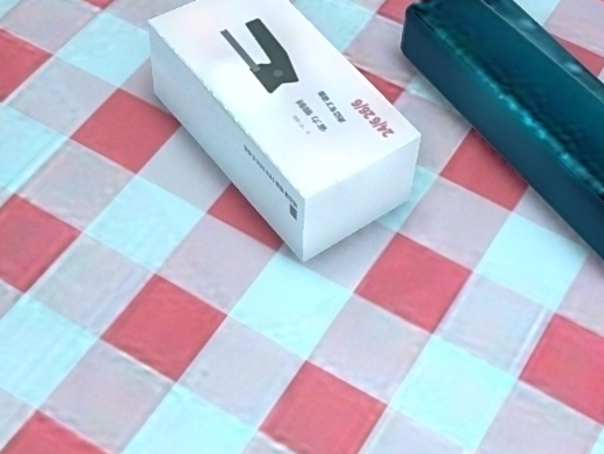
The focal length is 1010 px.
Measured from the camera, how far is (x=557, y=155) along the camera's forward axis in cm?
45.2

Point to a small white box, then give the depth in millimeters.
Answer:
(295, 132), 438 millimeters

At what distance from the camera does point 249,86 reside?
453 millimetres

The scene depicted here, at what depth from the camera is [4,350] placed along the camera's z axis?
427 mm

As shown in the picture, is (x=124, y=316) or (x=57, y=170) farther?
(x=57, y=170)

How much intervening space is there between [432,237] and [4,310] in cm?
19.3

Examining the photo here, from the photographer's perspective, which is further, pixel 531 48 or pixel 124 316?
pixel 531 48

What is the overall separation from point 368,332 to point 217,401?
0.236ft

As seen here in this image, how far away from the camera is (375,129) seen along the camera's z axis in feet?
1.443

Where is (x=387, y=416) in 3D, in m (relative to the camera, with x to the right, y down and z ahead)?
(0.035, 0.078, 0.412)

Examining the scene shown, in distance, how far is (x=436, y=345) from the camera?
1.416 feet

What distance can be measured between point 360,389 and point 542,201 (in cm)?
13.5

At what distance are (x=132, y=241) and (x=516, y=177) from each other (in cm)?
18.6

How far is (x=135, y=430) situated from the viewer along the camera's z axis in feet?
1.334

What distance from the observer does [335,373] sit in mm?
423

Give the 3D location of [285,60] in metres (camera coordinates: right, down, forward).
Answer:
(-0.007, -0.075, 0.463)

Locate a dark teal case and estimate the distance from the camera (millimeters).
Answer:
(584, 118), 463 millimeters

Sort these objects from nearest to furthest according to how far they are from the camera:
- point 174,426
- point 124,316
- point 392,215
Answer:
point 174,426, point 124,316, point 392,215

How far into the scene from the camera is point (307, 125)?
0.440m
